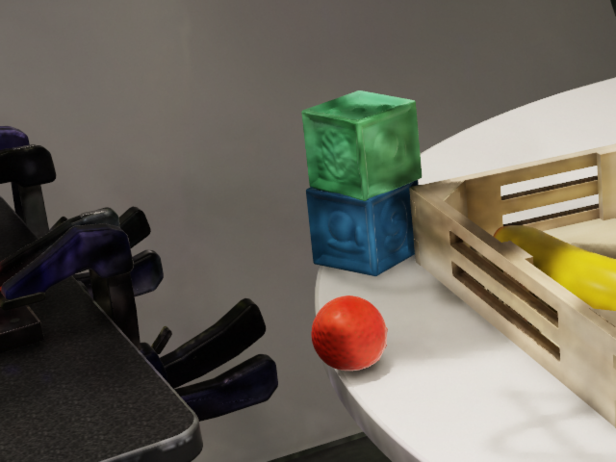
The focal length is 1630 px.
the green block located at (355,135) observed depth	3.4ft
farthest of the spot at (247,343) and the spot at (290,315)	the spot at (290,315)
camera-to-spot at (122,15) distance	6.9ft
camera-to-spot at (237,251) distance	7.4ft
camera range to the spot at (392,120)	3.5ft
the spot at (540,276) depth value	3.0ft
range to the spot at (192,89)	7.1ft
